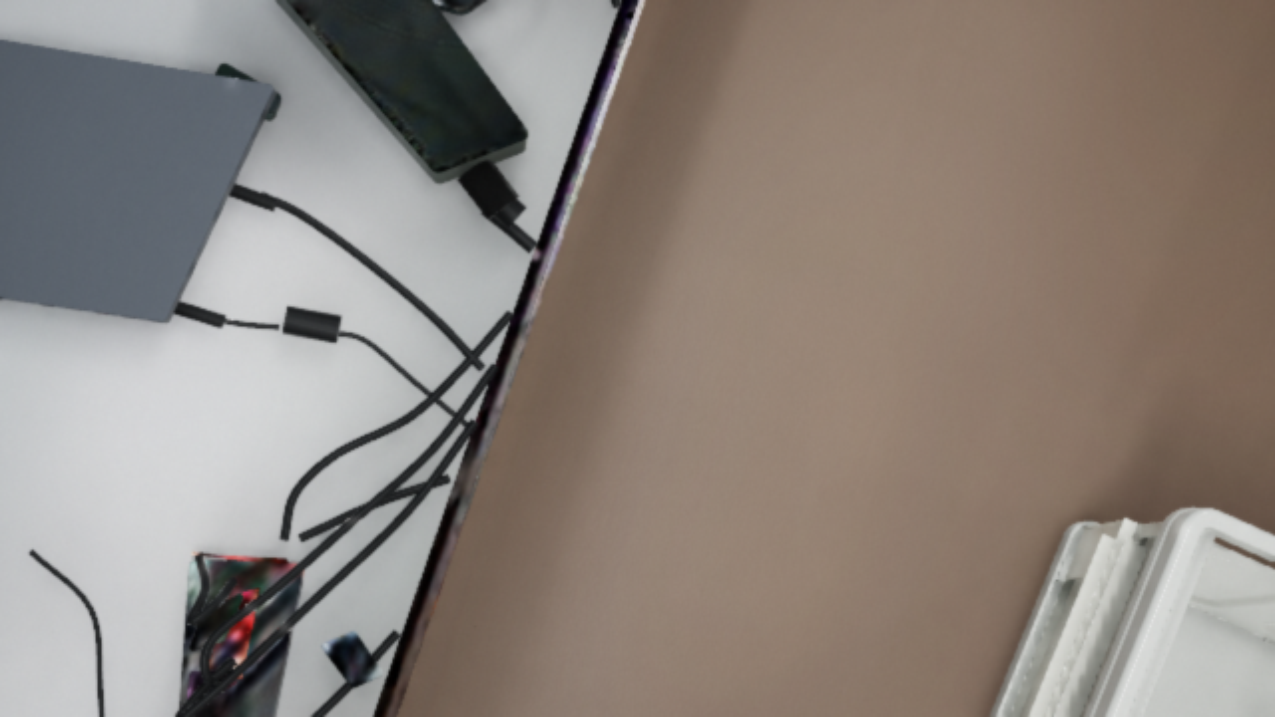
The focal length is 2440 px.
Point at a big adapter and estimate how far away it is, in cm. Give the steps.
Position in the image: (397, 84)
Edge pixels: (376, 116), (462, 41)
Size in pixels = sqrt((462 - 376)**2 + (116 - 41)**2) = 114 px
True size ~ 6.8 cm
Depth = focal length * true size / size in pixels = 2440 * 6.8 / 114 = 145.5 cm
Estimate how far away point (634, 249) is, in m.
1.464
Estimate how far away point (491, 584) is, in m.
1.433
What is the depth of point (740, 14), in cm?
148.6
